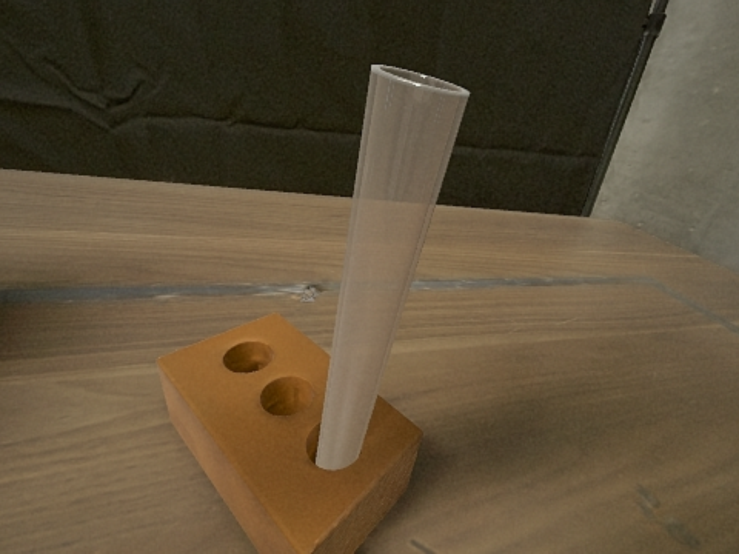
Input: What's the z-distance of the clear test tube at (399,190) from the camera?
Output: 5.2 centimetres
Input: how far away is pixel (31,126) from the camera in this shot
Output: 41.6 centimetres
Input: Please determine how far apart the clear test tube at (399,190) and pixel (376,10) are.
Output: 49.6 centimetres
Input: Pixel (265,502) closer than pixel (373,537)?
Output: yes
